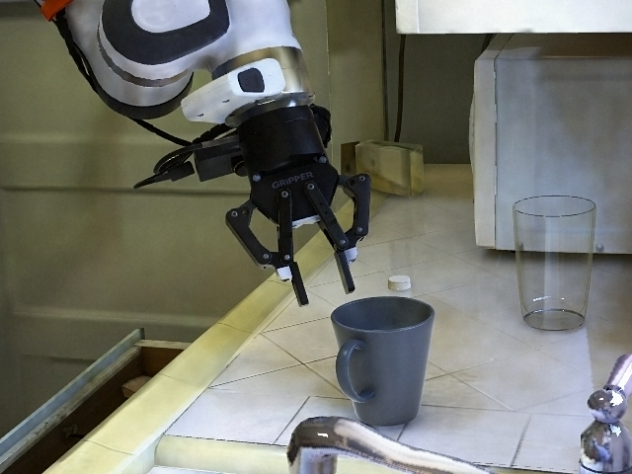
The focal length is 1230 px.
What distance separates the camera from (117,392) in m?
1.584

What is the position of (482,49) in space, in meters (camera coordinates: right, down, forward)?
(0.269, -0.302, 1.983)

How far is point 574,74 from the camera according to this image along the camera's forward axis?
1.466 metres

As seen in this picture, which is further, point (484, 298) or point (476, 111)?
point (476, 111)

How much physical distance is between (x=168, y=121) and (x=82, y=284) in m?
0.408

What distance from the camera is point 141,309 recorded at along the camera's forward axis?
8.208ft

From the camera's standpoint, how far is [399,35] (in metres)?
2.040

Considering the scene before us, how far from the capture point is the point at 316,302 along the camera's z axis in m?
1.441

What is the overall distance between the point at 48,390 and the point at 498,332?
153.7cm

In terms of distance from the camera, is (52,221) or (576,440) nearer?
(576,440)

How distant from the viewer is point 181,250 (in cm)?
243.8

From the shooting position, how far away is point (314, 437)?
0.628 m

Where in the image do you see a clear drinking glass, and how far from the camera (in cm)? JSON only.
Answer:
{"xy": [547, 246], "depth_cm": 126.8}

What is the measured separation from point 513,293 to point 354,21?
769 millimetres

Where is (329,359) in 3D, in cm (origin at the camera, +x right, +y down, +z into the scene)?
(1.4, 12.7, 126.8)

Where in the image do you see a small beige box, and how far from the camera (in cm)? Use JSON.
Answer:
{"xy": [401, 161], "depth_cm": 186.8}

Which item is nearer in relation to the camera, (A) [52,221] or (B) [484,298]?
(B) [484,298]

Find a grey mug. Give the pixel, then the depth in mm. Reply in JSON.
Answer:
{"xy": [397, 335], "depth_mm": 1060}

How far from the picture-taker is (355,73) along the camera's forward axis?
6.790 ft

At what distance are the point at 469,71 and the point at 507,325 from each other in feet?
2.567
